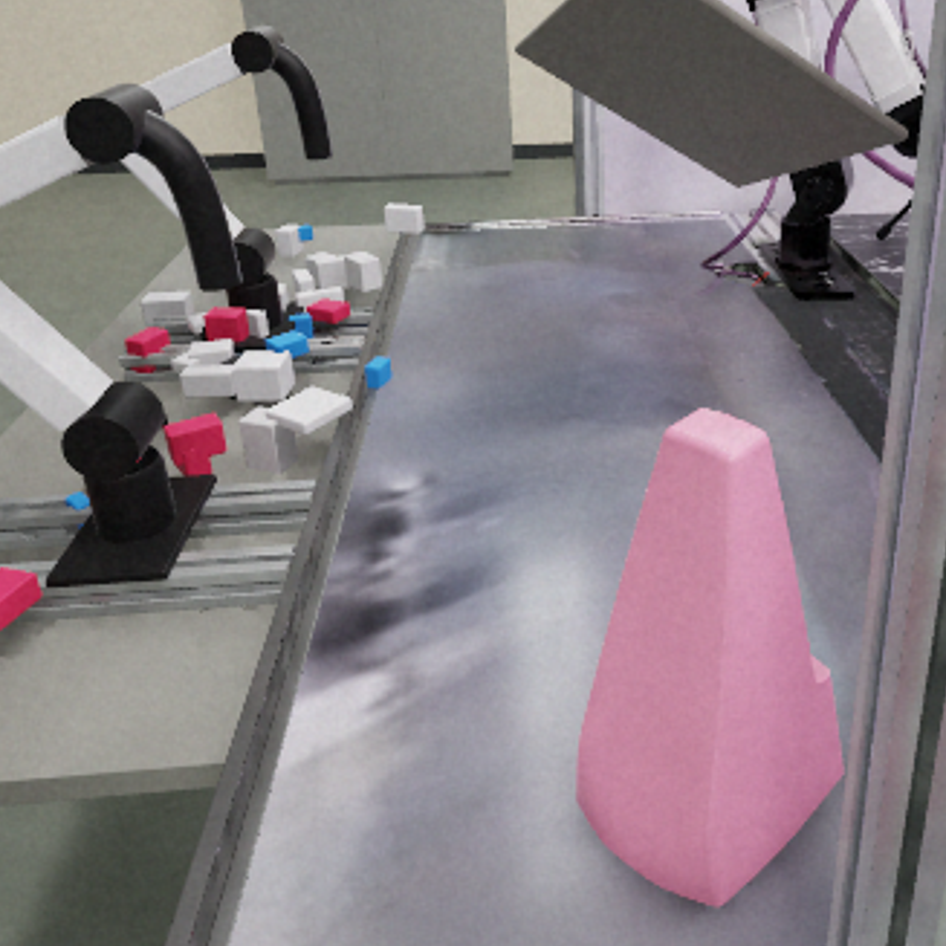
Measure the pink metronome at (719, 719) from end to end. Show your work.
Actual size ≈ 18.8 cm
Endpoints: (673, 890), (781, 496)
Apparent size = √((781 − 673)² + (890 − 496)²) = 409 px
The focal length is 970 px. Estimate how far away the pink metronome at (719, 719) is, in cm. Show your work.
Distance from the camera = focal length × actual size ÷ apparent size = 970 × 18.8 ÷ 409 = 44.6 cm
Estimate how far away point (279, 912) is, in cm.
43.8
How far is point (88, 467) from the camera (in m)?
0.664
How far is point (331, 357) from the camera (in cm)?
104.2
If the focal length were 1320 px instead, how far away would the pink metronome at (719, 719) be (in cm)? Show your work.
Distance from the camera = focal length × actual size ÷ apparent size = 1320 × 18.8 ÷ 409 = 60.7 cm
